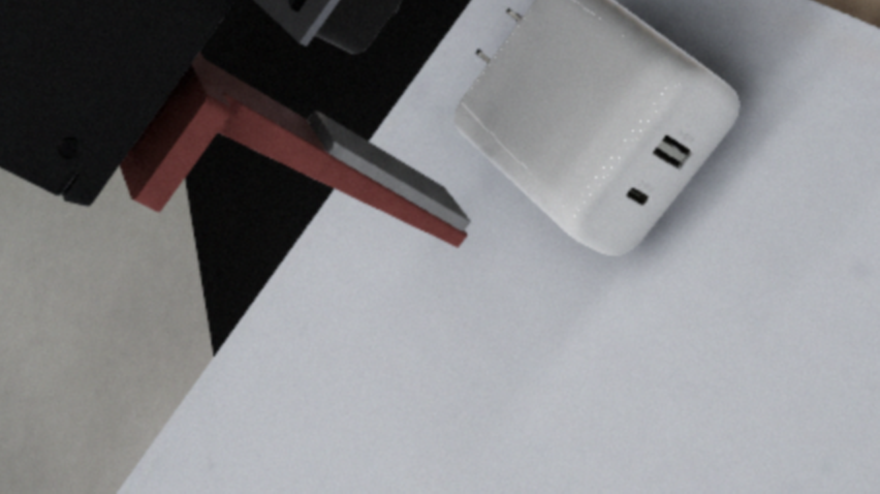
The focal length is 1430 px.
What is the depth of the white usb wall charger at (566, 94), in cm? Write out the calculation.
Actual size ≈ 5.4 cm
Opposite edges: (502, 44), (684, 187)
Apparent size = sqrt((684 - 502)^2 + (187 - 44)^2) = 231 px
Depth = focal length * actual size / apparent size = 1430 * 5.4 / 231 = 33.4 cm
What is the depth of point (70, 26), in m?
0.262
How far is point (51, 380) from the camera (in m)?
1.491
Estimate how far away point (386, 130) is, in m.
0.398
